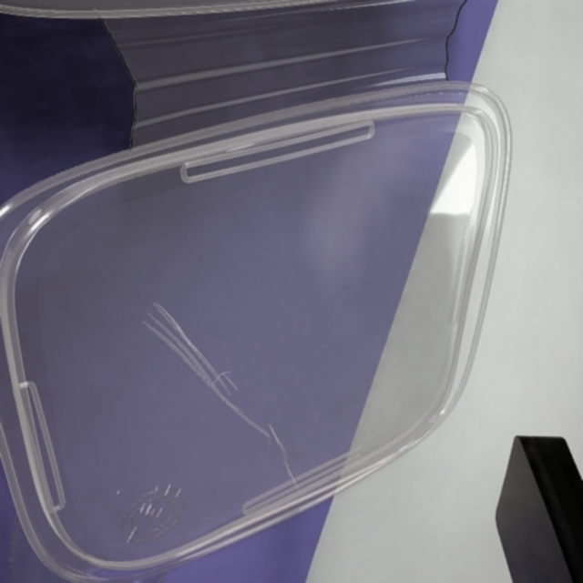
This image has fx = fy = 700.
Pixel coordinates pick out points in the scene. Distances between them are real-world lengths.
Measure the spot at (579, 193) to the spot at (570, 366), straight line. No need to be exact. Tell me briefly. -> ~8 cm
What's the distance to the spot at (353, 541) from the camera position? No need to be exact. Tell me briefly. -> Somewhere near 28 cm.
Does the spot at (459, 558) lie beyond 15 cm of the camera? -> yes
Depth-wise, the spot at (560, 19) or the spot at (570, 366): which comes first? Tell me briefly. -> The spot at (560, 19) is closer to the camera.
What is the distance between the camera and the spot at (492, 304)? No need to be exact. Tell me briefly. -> I'd say 30 cm.
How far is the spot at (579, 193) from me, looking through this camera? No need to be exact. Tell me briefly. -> Around 32 cm.
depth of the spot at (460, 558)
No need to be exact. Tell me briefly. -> It's 32 cm away.
